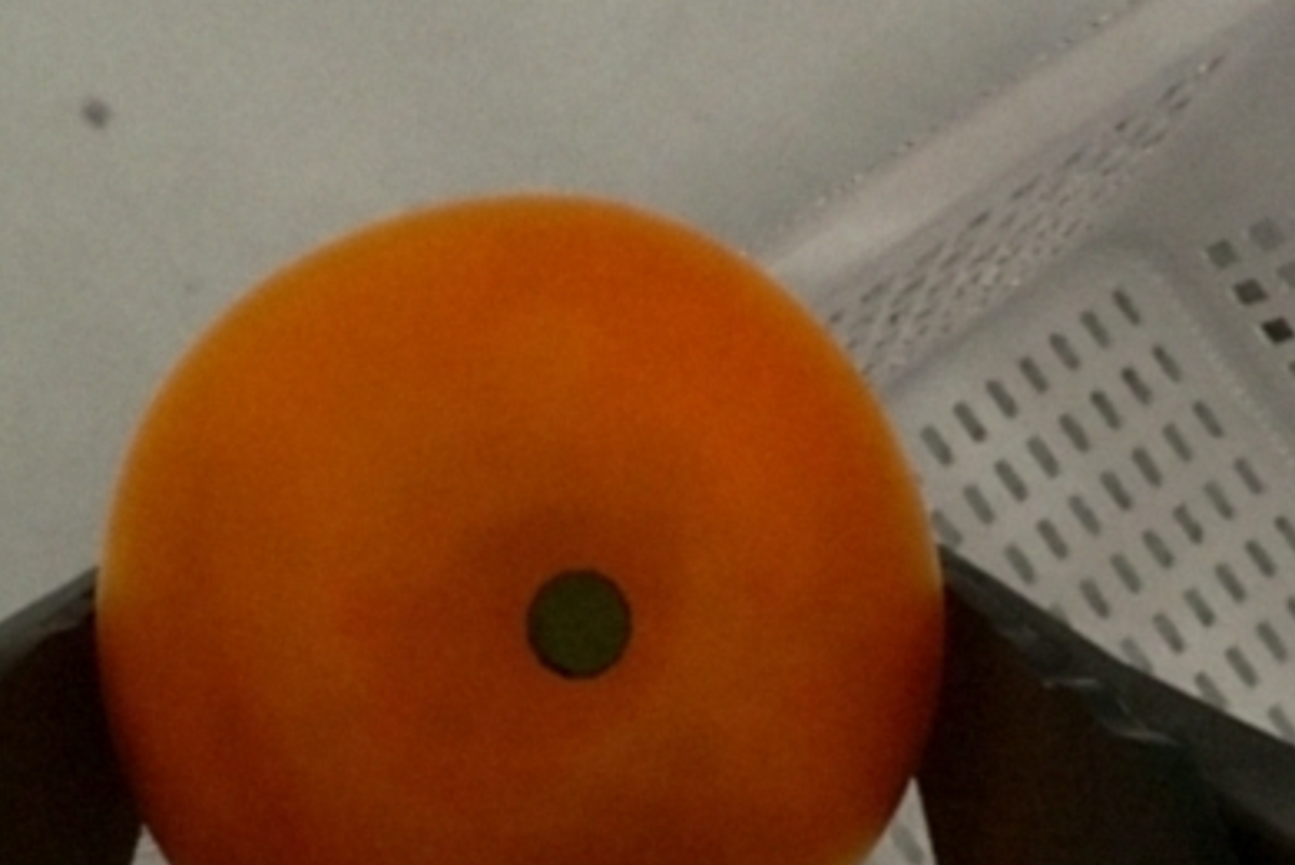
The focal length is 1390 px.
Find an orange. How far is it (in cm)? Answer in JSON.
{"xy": [418, 773], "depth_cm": 9.7}
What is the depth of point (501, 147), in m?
0.319
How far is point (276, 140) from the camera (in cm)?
31.3
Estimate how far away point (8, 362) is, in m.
0.298
